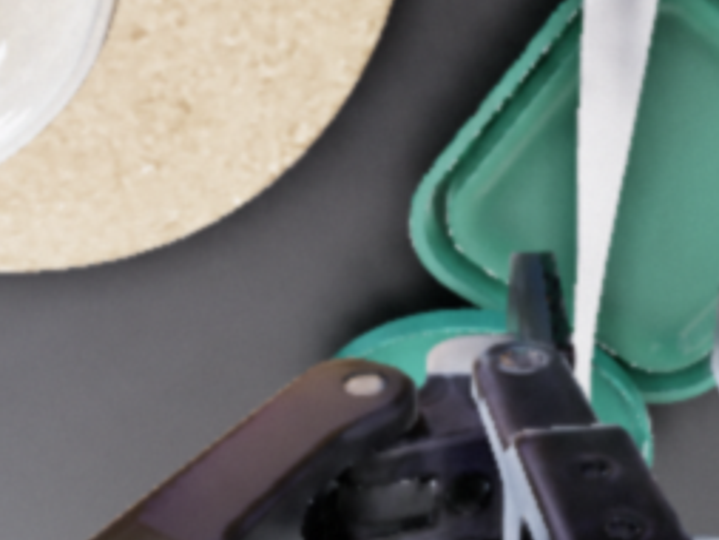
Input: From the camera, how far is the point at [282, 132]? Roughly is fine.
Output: 21 cm
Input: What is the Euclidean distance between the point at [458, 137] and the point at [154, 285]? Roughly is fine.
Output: 8 cm
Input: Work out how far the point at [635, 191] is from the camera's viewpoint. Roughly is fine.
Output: 22 cm
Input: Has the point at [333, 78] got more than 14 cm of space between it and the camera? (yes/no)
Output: Yes
